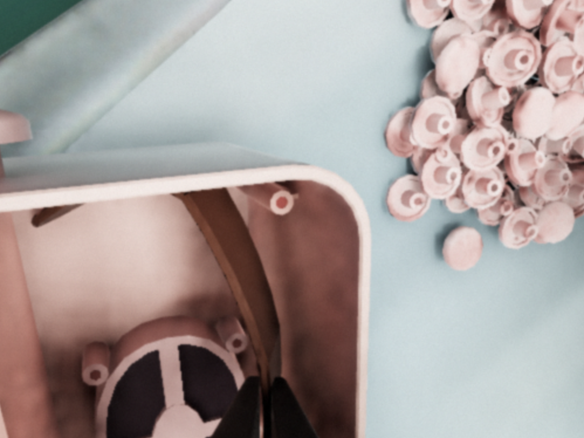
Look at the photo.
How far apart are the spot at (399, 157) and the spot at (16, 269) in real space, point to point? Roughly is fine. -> 12 centimeters
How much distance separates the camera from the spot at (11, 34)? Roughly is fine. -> 12 centimeters
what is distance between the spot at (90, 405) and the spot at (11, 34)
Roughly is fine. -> 11 centimeters
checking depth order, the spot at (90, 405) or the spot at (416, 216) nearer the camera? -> the spot at (90, 405)
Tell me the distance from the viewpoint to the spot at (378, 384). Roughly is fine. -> 17 centimeters
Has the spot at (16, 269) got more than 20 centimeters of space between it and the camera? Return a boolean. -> false
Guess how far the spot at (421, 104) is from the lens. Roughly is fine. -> 13 centimeters
